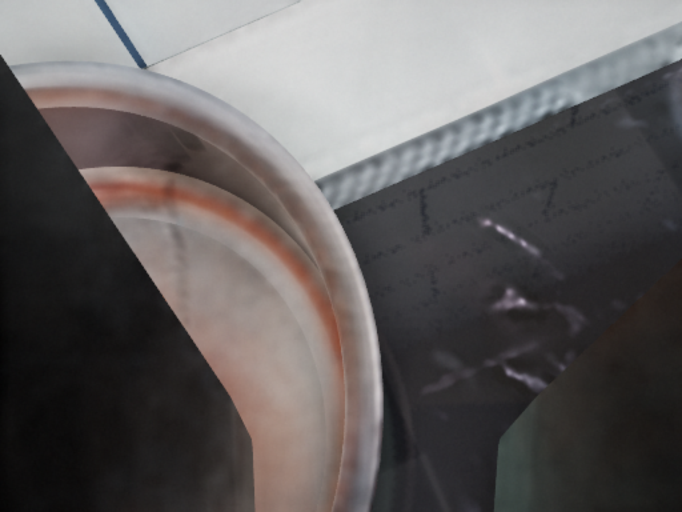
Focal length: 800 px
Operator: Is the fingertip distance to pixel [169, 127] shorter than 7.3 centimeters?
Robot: yes
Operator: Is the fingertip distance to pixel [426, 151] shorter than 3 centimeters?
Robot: no
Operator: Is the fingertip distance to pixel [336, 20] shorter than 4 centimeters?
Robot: no
